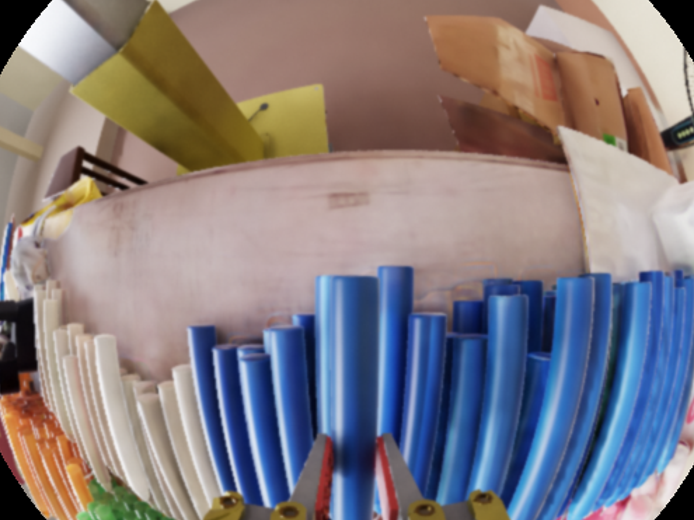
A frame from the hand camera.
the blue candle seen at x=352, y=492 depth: 104 mm
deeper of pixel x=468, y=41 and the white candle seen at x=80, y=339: Pixel x=468, y=41
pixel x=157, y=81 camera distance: 265 mm
